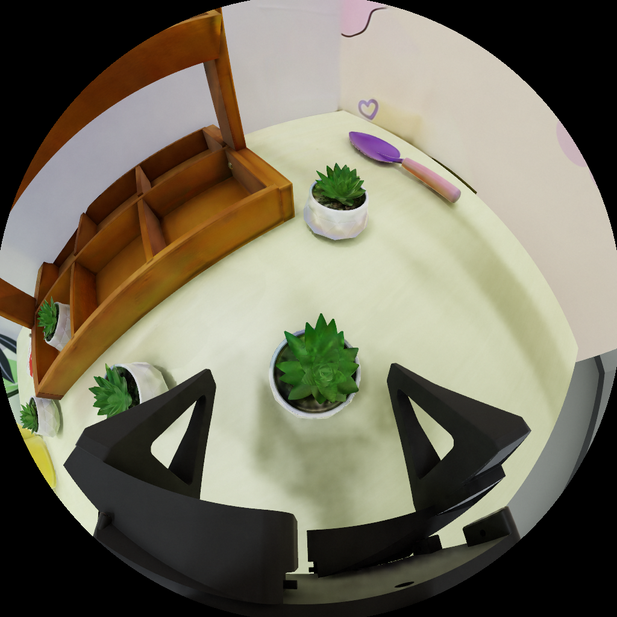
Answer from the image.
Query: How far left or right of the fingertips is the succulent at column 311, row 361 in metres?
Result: 0.006 m right
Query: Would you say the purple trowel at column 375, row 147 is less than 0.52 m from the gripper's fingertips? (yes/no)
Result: Yes
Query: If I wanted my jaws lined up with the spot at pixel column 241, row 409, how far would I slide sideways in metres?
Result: 0.048 m left
